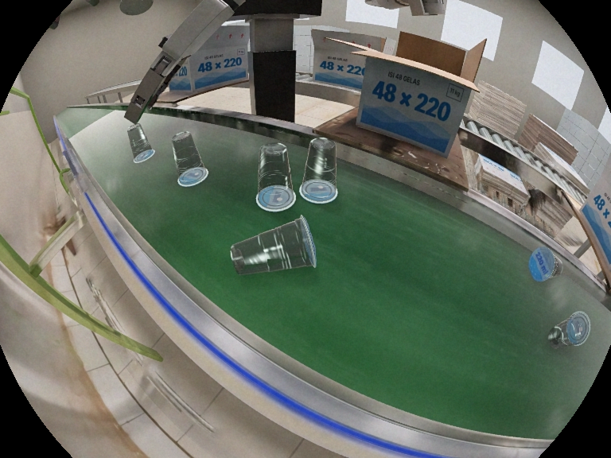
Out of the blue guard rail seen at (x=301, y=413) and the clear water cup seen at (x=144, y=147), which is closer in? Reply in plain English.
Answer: The blue guard rail is the nearer one.
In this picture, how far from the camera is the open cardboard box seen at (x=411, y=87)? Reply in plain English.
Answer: 344mm from the camera.
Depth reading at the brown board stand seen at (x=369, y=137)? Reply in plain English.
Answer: Around 414mm.
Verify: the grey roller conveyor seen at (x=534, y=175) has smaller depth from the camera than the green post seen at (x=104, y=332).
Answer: No
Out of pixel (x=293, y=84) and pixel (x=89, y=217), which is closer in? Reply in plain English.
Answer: I'd say pixel (x=89, y=217).
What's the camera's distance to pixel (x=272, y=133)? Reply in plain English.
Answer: Approximately 485mm.
